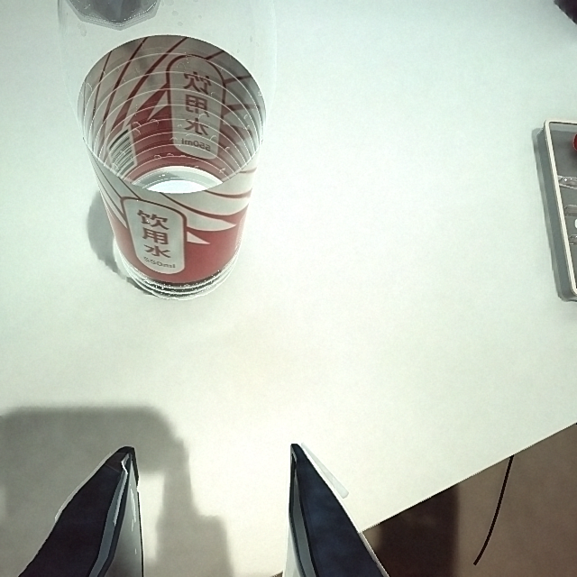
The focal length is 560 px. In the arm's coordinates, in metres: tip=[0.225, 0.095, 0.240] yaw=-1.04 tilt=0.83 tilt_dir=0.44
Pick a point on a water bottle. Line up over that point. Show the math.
Water bottle: pixel (169, 132)
Where the gripper would land: (201, 472)
Error right in the picture ≈ -0.013 m
Error up in the picture ≈ 0.087 m
Picture right, in the arm's axes = (cos(yaw), sin(yaw)) = (cos(-1.04), sin(-1.04)) = (0.506, -0.862)
Picture up, in the arm's axes = (-sin(yaw), cos(yaw)) = (0.862, 0.506)
Move = error right * picture right + error up * picture up = -0.013 * (0.506, -0.862) + 0.087 * (0.862, 0.506) = (0.068, 0.055) m
New position = tip + move = (0.225, 0.095) + (0.068, 0.055) = (0.293, 0.150) m
Length of the move = sqrt(0.068^2 + 0.055^2) = 0.087 m
Lined up before moving (within 0.02 m)? 0.087 >= 0.02, so no
